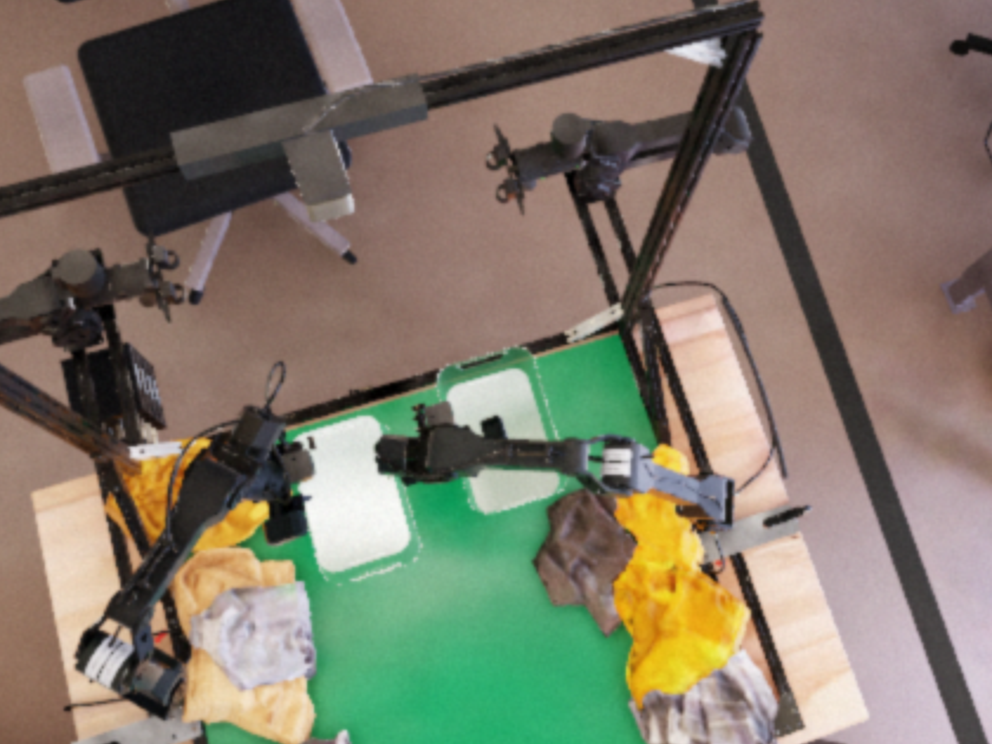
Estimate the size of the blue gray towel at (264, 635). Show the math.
Physical size ≈ 18.1 cm
Edges: (194, 644), (311, 630)
Size in the image = √((311 - 194)² + (644 - 630)²) = 118 px
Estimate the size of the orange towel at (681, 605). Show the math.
Physical size ≈ 19.5 cm
Edges: (675, 562), (694, 684)
Size in the image = √((694 - 675)² + (684 - 562)²) = 123 px
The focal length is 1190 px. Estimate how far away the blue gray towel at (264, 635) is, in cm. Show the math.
Distance from the camera = focal length · physical size / size in the image = 1190 · 18.1 / 118 = 182.5 cm
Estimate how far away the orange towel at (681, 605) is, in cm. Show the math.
Distance from the camera = focal length · physical size / size in the image = 1190 · 19.5 / 123 = 188.7 cm
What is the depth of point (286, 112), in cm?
104.5
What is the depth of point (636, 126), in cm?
202.4
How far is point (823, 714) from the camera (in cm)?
197.1
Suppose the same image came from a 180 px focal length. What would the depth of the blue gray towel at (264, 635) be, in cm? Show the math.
Distance from the camera = focal length · physical size / size in the image = 180 · 18.1 / 118 = 27.6 cm
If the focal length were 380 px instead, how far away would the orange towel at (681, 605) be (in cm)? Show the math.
Distance from the camera = focal length · physical size / size in the image = 380 · 19.5 / 123 = 60.2 cm
